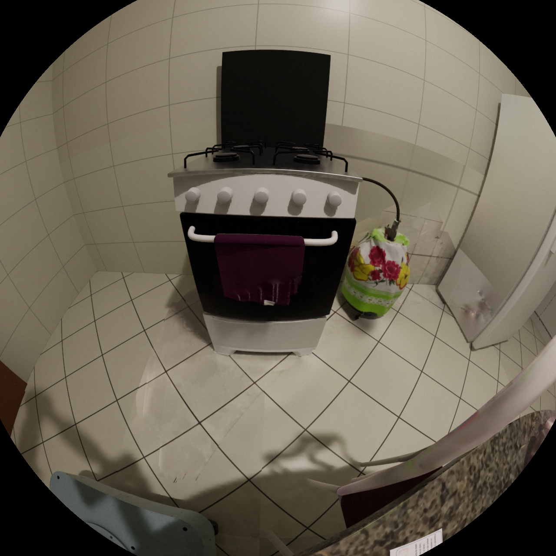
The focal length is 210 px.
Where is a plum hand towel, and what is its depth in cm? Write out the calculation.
Position in the image: (275, 260)
Edge pixels: (218, 268), (302, 271)
Size in the image = √((302 − 218)² + (271 − 268)²) = 84 px
Real size ≈ 23.1 cm
Distance = focal length × real size ÷ size in the image = 210 × 23.1 ÷ 84 = 57.8 cm
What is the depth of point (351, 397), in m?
0.871
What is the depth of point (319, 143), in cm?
88.8
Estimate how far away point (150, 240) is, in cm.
130.8
